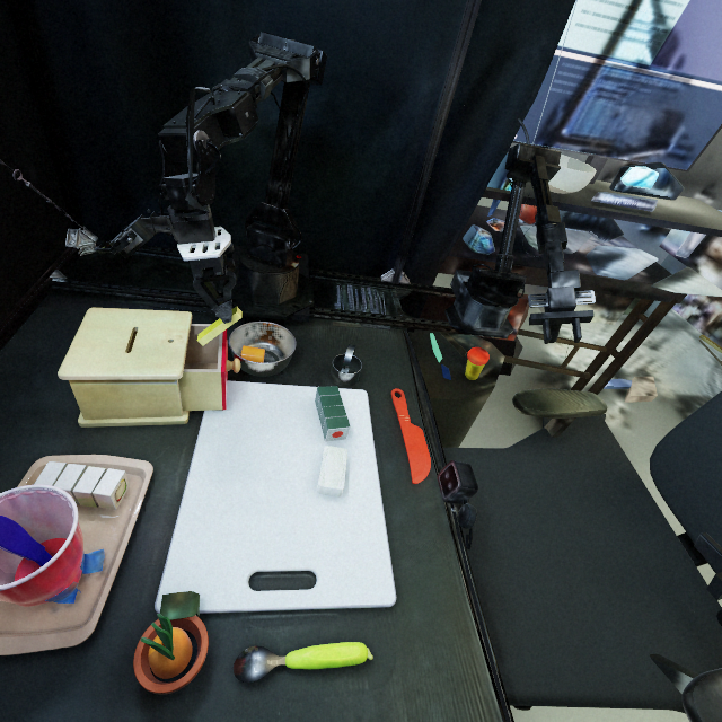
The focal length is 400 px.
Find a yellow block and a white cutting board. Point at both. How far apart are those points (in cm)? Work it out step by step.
Yellow block: pixel (210, 332), depth ≈ 58.9 cm
White cutting board: pixel (232, 486), depth ≈ 56.2 cm
Gap across the image ≈ 22.3 cm
Depth gap = 58.9 − 56.2 = 2.7 cm
Total distance = √(gap across the image² + depth gap²) = √(22.3² + 2.7²) = 22.5 cm
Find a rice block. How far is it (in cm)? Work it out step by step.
Location: (329, 478)
Edge pixels: (329, 495), (337, 446)
Size in the image = √((337 − 329)² + (495 − 446)²) = 50 px
True size ≈ 7.4 cm
Depth = focal length × true size ÷ size in the image = 400 × 7.4 ÷ 50 = 59.2 cm
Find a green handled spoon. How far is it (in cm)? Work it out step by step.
Location: (248, 661)
Edge pixels: (233, 667), (365, 645)
Size in the image = √((365 − 233)² + (667 − 645)²) = 134 px
True size ≈ 14.0 cm
Depth = focal length × true size ÷ size in the image = 400 × 14.0 ÷ 134 = 41.8 cm
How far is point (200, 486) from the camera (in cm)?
55.3
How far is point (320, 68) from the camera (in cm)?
66.5
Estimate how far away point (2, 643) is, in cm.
39.2
